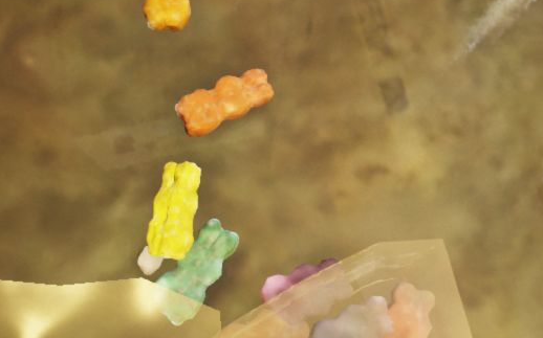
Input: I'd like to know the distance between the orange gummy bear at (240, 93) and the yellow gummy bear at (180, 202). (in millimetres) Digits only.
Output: 37
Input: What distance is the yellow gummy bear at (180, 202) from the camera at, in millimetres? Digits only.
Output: 140
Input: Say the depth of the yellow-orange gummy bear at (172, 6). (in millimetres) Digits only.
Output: 160
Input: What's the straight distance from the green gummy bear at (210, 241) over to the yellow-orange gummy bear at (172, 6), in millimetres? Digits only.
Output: 74
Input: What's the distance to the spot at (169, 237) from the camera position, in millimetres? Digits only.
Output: 137
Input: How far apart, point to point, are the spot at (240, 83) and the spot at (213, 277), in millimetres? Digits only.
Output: 58
